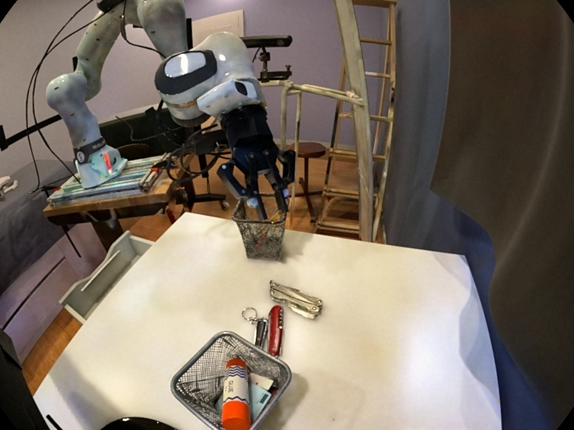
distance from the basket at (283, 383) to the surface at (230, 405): 0.057 m
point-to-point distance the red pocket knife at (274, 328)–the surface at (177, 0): 0.653 m
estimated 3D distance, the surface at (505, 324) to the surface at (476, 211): 0.253 m
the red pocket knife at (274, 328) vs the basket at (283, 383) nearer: the basket
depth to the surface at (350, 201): 2.067 m
